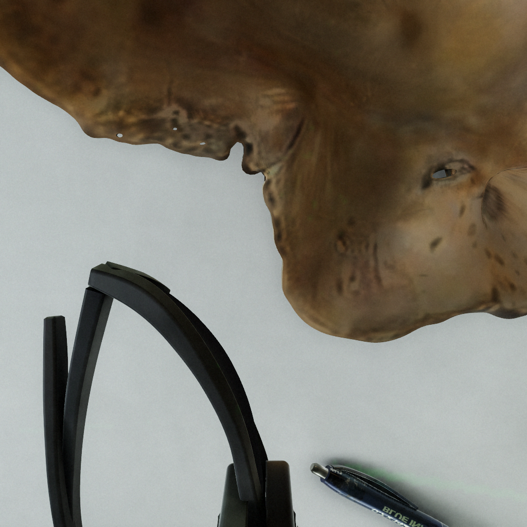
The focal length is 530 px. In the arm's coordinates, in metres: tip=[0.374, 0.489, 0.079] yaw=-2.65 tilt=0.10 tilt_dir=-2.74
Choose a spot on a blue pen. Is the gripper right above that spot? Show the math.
Blue pen: at (397, 508)
Going straight down, the gripper lands at: (240, 368)
Error right in the picture ~ 0.075 m
Error up in the picture ~ -0.071 m
Picture right, in the arm's axes = (cos(yaw), sin(yaw)) = (cos(-2.65), sin(-2.65)) = (-0.882, -0.472)
Picture up, in the arm's axes = (-sin(yaw), cos(yaw)) = (0.472, -0.882)
Move = error right * picture right + error up * picture up = 0.075 * (-0.882, -0.472) + (-0.071) * (0.472, -0.882) = (-0.100, 0.027) m
Target = tip + move = (0.374, 0.489) + (-0.100, 0.027) = (0.274, 0.516) m
Length of the move = sqrt((-0.100)**2 + 0.027**2) = 0.104 m
Lined up (within 0.02 m)? 0.104 >= 0.02, so no
